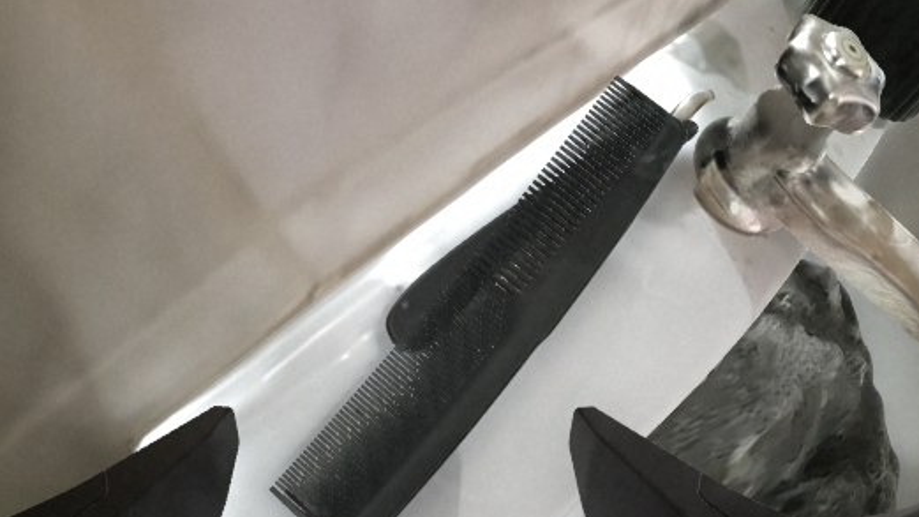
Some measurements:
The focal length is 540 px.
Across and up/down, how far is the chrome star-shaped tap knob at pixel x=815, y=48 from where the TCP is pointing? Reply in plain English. Slide 10.7 cm right and 8.8 cm up.
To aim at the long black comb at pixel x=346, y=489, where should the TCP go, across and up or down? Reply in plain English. 1.6 cm left and 3.3 cm down.
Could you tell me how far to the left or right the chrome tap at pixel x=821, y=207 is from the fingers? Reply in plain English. Approximately 12.7 cm right.
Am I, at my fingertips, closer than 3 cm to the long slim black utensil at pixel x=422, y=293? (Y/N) N.
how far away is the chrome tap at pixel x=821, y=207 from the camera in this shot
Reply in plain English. I'd estimate 13.2 cm.
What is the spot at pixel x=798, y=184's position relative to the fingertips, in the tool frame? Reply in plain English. Estimate: 12.1 cm right, 4.8 cm up and 4.3 cm forward.
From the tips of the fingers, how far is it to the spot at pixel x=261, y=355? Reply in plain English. It measures 6.4 cm.
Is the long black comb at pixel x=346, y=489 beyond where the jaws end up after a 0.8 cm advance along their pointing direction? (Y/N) Y.
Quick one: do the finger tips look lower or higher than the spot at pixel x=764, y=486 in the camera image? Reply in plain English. In the camera image, the finger tips appear higher than the spot at pixel x=764, y=486.
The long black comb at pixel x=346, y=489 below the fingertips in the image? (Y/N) Y.
